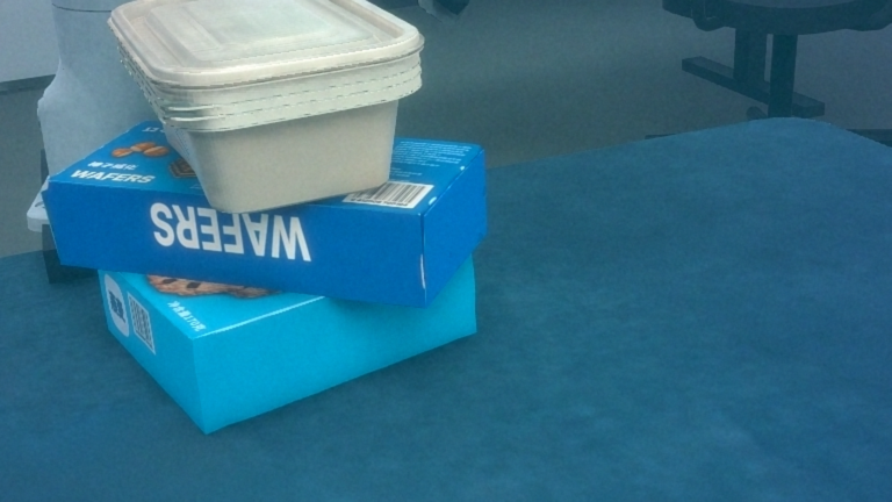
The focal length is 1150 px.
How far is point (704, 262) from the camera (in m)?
0.682
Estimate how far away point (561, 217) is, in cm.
75.4
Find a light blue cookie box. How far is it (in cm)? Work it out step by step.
Position in the image: (267, 366)
Endpoints: (130, 353), (458, 338)
Apparent span = sqrt((458 - 130)**2 + (353 - 338)**2) = 328 px
Real span ~ 17.0 cm
Depth = focal length * real span / apparent span = 1150 * 17.0 / 328 = 59.6 cm
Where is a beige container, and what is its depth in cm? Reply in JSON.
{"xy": [350, 144], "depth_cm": 51.8}
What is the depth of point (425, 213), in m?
0.518
